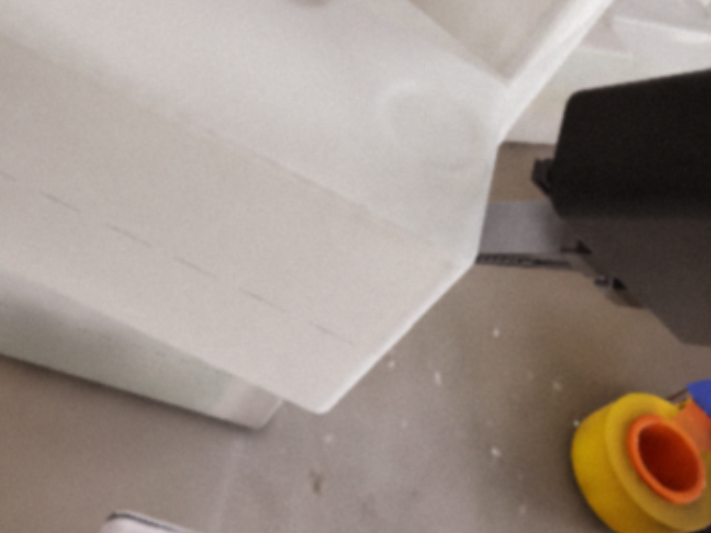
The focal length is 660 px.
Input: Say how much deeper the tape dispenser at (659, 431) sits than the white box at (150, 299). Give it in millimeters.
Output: 294
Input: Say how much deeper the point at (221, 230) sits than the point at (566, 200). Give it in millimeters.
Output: 64
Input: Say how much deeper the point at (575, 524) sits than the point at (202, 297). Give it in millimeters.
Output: 279
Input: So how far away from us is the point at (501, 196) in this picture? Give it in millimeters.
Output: 766
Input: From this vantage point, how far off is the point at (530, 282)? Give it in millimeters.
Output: 708
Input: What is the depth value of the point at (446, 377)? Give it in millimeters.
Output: 603
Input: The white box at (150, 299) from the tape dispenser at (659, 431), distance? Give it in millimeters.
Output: 485
